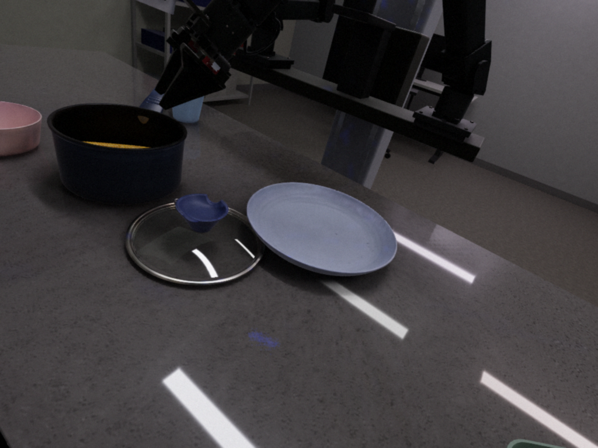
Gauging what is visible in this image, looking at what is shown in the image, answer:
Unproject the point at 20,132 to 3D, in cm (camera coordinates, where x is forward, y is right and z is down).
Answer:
(46.7, -39.6, -13.0)

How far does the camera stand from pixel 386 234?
50.9cm

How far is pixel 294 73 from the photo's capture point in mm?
876

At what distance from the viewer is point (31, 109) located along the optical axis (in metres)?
0.521

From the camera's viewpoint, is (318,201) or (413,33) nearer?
(318,201)

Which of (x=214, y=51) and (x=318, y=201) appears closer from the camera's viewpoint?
(x=214, y=51)

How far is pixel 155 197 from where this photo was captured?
464 millimetres

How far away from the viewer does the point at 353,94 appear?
31.36 inches

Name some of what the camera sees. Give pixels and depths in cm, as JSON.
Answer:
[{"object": "dark blue pot", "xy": [122, 168], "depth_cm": 41.4}, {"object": "glass pot lid", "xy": [157, 234], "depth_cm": 39.2}, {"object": "light blue plate", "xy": [292, 209], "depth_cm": 52.9}]

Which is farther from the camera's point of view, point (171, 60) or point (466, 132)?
point (466, 132)

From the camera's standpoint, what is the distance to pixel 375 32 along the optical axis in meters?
0.723

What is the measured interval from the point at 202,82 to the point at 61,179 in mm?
238

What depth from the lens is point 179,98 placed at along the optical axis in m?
0.410

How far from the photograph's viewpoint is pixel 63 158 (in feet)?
1.358

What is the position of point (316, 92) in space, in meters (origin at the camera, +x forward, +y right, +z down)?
(0.801, 0.042, -0.321)

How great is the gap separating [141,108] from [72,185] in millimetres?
171

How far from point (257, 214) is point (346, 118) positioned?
66.3 centimetres

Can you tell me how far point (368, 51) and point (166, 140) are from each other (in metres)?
0.496
